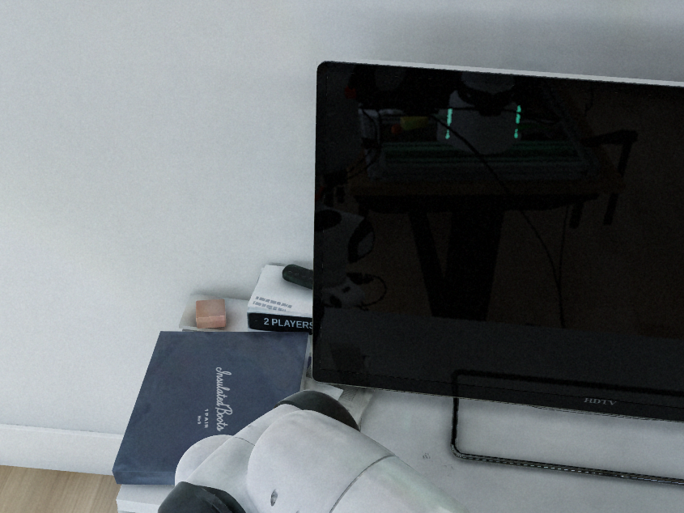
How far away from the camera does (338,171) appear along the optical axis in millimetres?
1178

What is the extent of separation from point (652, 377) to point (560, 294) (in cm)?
22.6

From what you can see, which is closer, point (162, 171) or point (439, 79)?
point (439, 79)

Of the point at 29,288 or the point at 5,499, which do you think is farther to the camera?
the point at 5,499

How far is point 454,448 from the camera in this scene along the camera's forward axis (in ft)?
4.47

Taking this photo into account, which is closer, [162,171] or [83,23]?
[83,23]

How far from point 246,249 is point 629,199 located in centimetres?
70.9

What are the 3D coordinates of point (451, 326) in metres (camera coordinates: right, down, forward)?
(0.171, 0.109, 1.324)

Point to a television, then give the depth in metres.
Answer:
(519, 284), 1.260 metres

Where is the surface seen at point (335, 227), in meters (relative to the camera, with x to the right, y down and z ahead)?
(-0.010, -0.042, 1.236)

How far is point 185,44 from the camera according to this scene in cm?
131.8

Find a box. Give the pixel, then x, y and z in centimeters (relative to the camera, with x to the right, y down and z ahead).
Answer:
(256, 324), at (-15.3, 12.2, 150.4)

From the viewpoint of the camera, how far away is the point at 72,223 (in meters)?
1.57

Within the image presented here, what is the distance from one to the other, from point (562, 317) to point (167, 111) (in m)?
0.71

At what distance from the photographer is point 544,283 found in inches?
49.37

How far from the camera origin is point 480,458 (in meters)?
1.35

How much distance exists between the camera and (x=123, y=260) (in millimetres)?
1618

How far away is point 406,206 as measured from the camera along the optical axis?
120.0 cm

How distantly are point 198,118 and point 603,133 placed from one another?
2.147 feet
